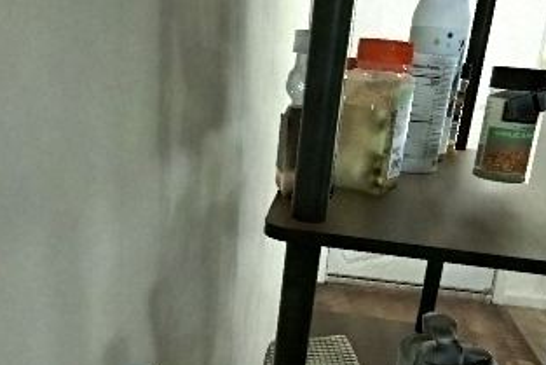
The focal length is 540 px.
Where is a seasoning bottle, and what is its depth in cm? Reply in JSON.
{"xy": [363, 154], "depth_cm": 53.6}
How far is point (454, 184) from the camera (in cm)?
63.7
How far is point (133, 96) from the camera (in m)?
0.414
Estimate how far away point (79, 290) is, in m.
0.355
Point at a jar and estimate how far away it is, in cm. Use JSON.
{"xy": [501, 135], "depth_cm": 56.3}
